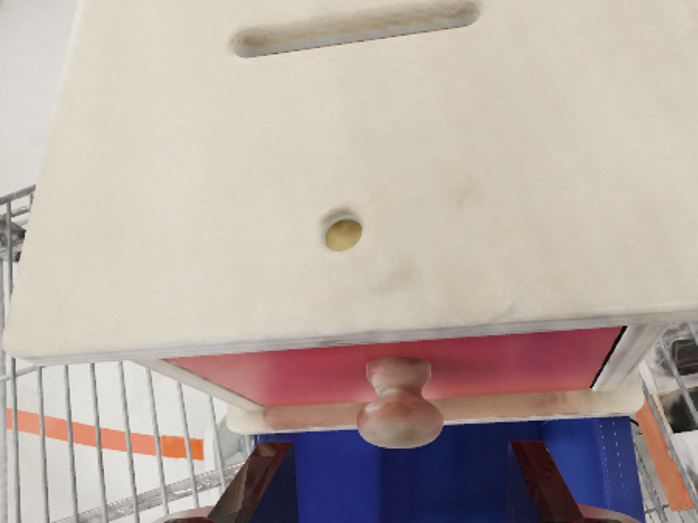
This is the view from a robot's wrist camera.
How far is pixel (62, 120) laterally from where the fingertips are (cm)? Return JSON. Use signs: + is right.
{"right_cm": -8.1}
Sideways distance, fingertips to pixel (473, 62) (cm)? Return JSON. Use signs: + is right.
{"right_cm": 1.6}
What's the left-right and up-down distance between where the gripper is pointing and pixel (590, 332) (cm)? Return JSON. Use signs: + is right and up.
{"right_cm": 4.5, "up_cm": 3.2}
Give the up/down error between the gripper's forward axis and pixel (62, 120), measured in the wrist camera view. Give it in cm. Return JSON. Positive means up.
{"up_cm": 8.2}
i need the depth for pixel (62, 120)
Give it in cm. Return JSON.
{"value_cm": 13.7}
What is the forward (approach-axis) distance from the jaw tips to pixel (590, 332) (cm)? Return JSON.
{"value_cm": 1.2}
